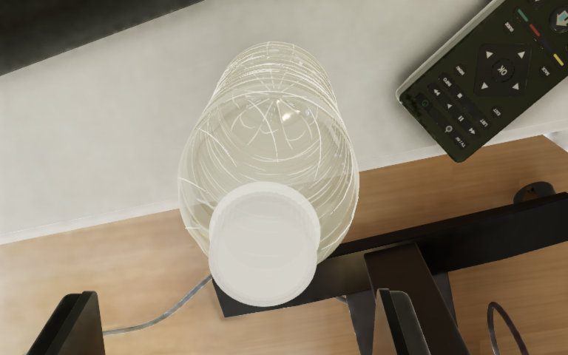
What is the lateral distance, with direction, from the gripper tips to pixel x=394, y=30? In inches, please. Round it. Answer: Right by 3 inches.
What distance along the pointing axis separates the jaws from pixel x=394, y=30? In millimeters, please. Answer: Approx. 214 millimeters.
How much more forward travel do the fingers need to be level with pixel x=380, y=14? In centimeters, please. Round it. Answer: Approx. 21 centimeters.
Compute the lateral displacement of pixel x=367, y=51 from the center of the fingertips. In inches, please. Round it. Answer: Right by 2 inches.
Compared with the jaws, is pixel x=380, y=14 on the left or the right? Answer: Right.
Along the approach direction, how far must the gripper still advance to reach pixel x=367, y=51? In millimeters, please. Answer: Approx. 214 millimeters.
